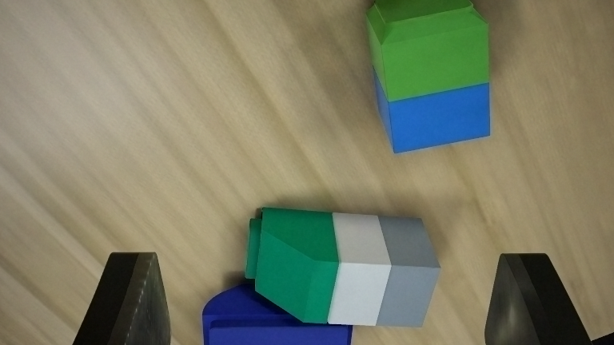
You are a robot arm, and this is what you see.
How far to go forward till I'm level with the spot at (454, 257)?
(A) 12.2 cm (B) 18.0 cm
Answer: (A)
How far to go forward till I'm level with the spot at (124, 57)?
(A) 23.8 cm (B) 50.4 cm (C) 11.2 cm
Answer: (C)
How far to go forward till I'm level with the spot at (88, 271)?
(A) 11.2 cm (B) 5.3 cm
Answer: (A)
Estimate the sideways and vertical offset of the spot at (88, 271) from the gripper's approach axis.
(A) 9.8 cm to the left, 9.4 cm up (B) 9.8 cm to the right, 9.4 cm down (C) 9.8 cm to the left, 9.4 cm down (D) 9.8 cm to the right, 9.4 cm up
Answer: (C)
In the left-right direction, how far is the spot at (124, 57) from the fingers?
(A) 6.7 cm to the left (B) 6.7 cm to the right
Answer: (A)
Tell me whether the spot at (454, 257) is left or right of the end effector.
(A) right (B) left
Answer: (A)
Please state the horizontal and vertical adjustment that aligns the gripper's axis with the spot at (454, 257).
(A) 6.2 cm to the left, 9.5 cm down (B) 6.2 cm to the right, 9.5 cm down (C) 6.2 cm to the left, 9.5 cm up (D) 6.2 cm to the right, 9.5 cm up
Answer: (B)
